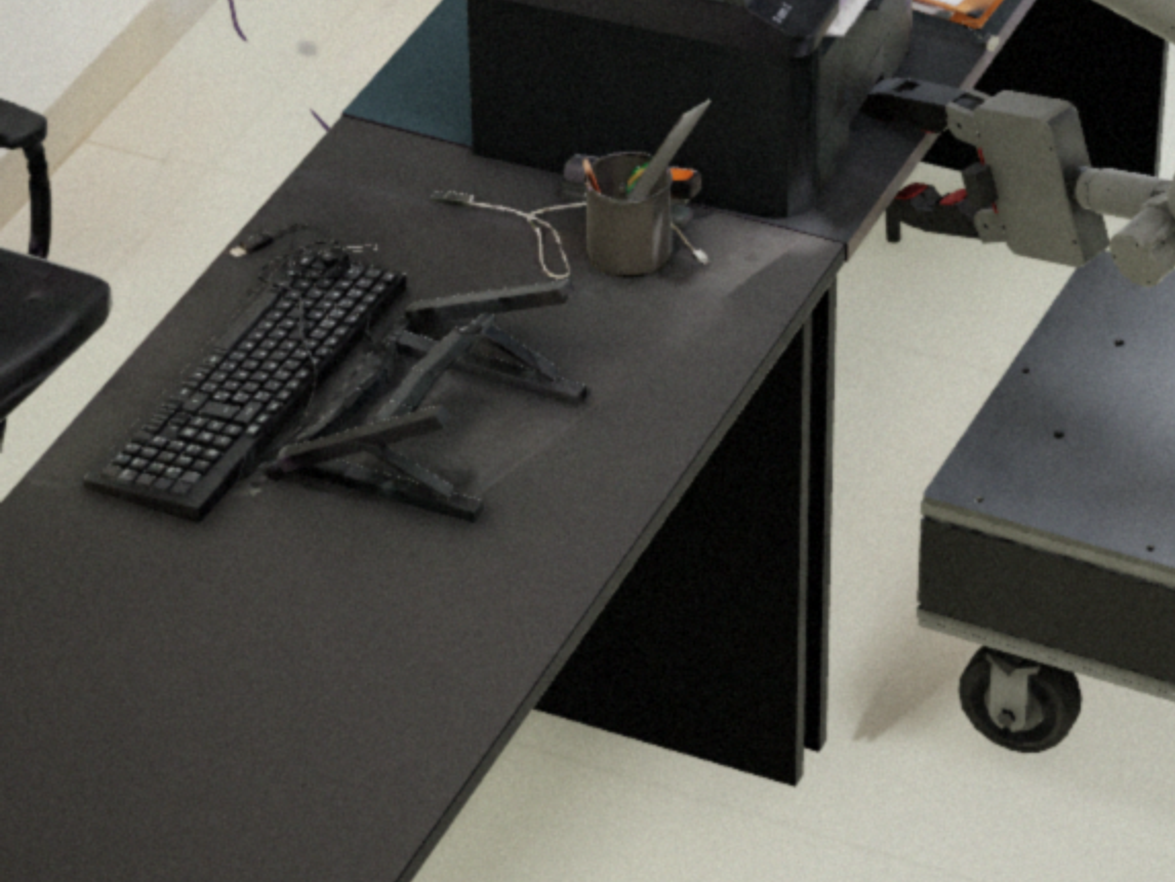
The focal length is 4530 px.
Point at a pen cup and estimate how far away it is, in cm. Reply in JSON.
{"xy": [614, 243], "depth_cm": 464.0}
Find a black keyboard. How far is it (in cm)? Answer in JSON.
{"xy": [230, 388], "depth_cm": 448.9}
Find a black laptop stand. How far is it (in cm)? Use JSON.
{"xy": [417, 493], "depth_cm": 436.7}
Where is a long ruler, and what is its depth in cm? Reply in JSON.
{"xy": [644, 179], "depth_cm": 457.4}
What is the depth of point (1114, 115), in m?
5.946
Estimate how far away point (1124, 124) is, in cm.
594.7
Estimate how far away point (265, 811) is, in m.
4.035
